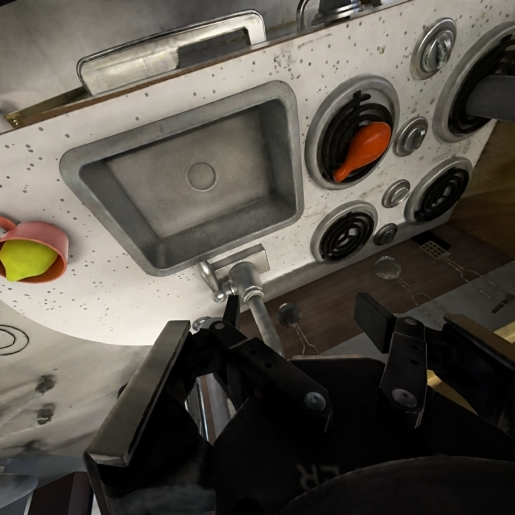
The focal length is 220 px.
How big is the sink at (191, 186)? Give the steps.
True size: about 25.3 cm
Opposite edges: (97, 219), (300, 150)
Apparent size = sqrt((300 - 97)^2 + (219 - 150)^2) = 214 px
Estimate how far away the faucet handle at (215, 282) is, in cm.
33.2
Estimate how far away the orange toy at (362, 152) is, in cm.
28.3
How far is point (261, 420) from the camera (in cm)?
6.5
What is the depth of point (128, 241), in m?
0.280
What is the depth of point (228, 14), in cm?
28.0
